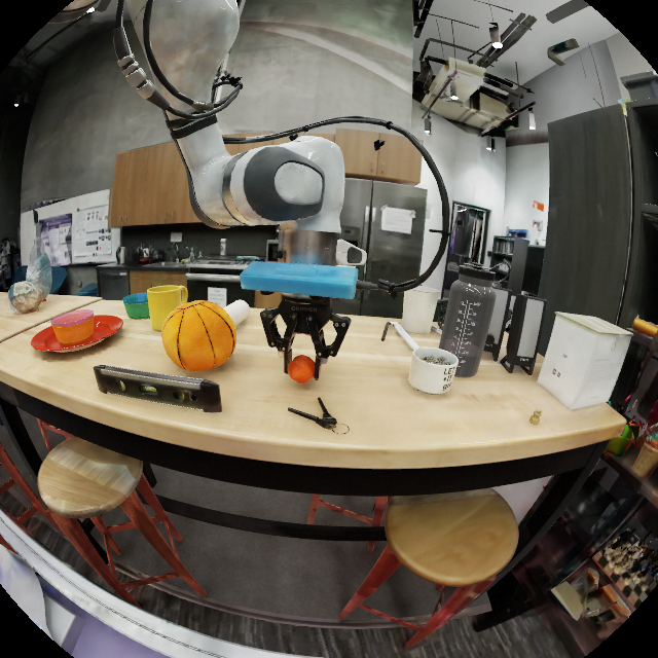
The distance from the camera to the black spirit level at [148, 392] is 350 millimeters.
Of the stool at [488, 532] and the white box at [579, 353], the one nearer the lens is the white box.
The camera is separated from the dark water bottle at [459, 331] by 483 millimeters.
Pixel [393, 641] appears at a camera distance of 557 millimeters.
